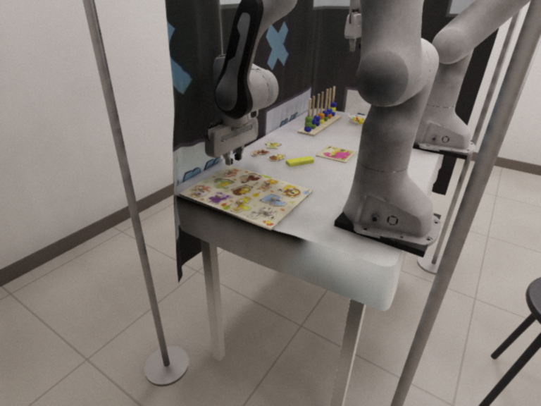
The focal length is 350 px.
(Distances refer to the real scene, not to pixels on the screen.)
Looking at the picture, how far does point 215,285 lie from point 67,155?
45.00 inches

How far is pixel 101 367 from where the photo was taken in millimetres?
1301

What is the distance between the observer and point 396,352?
1.378m

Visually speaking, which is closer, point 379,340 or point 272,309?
point 379,340

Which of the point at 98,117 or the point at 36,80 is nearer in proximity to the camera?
the point at 36,80

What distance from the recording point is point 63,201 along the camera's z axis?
5.862 feet

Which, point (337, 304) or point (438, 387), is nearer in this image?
point (438, 387)

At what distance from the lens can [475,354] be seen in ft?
4.526

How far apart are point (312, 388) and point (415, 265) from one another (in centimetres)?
91.2

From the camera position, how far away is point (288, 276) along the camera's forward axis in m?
1.741

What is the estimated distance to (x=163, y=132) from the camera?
2.202 metres

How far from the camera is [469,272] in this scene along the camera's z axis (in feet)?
5.882

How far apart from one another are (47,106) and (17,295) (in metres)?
0.878

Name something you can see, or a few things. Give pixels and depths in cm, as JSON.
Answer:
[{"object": "wooden animal peg puzzle board", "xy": [238, 185], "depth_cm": 98.1}]

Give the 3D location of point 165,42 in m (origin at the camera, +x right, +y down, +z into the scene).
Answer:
(-0.611, -0.930, 2.018)

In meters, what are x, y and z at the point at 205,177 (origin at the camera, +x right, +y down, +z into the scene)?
(-0.193, -0.076, 1.031)

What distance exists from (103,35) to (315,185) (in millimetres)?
1414

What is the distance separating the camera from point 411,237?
2.478 ft
